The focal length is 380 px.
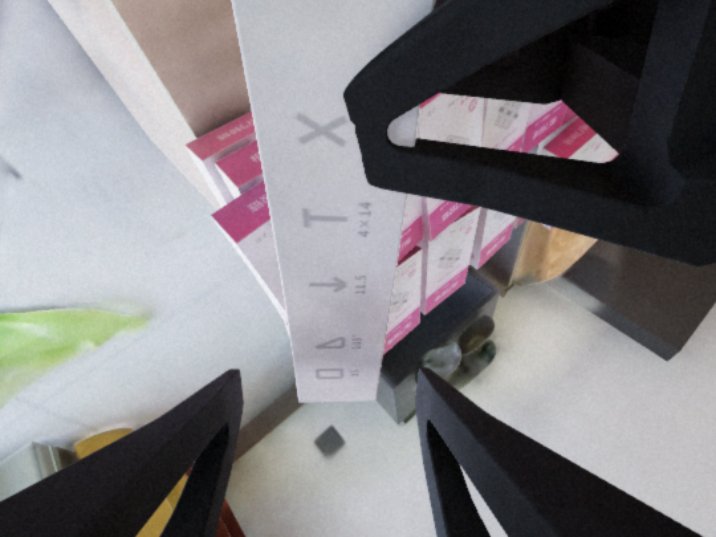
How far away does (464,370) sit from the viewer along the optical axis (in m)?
1.341

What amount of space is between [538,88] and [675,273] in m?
1.904

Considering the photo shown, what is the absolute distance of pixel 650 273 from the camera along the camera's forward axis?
5.141 feet

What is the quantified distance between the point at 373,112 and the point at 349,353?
0.073 meters

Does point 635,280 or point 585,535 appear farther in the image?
point 635,280

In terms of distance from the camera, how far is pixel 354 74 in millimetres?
62

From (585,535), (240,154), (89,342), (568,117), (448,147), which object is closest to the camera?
(585,535)

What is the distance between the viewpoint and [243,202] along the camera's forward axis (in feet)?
0.670

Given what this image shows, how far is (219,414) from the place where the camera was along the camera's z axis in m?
0.093

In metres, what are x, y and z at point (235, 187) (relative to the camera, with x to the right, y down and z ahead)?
(-0.067, -0.044, 0.211)

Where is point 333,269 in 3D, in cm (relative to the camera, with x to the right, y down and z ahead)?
(-0.6, 0.0, 9.2)

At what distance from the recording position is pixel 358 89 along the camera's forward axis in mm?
63

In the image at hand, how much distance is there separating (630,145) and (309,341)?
89 millimetres

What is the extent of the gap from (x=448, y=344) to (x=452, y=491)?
116.9cm

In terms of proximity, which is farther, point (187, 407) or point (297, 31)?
point (187, 407)

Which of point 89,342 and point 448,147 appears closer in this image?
point 448,147

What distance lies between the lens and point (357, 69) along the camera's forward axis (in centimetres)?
6.1

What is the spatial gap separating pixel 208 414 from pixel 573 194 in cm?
8.7

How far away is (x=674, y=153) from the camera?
0.062 meters

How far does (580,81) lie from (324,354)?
0.113 meters

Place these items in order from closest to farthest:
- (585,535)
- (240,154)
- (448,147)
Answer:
1. (585,535)
2. (448,147)
3. (240,154)

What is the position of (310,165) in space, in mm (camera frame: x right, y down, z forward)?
(-9, -19, 72)

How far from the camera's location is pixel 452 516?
0.293ft
